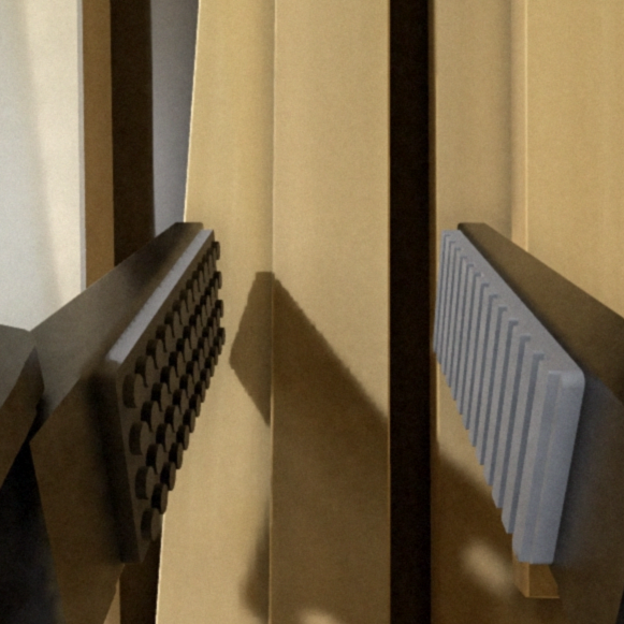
Along the camera's viewing axis, the surface at <502, 42> is 5.4 in out.
The depth of the surface at <335, 12> is 4.7 in.
The depth at the surface at <519, 372> is 2.5 in.
Going straight from the surface at <519, 372> to the surface at <364, 20> covers 3.3 in.
Measured point to point, the surface at <90, 318> and the surface at <348, 590> are 3.0 in apart.
The depth of the surface at <303, 379> is 4.5 in.
The distance from the surface at <502, 42> to the surface at <303, 379> is 3.5 in.
Comparing how far the surface at <90, 318> and the surface at <364, 20> are from the camera, the nearer is the surface at <90, 318>.
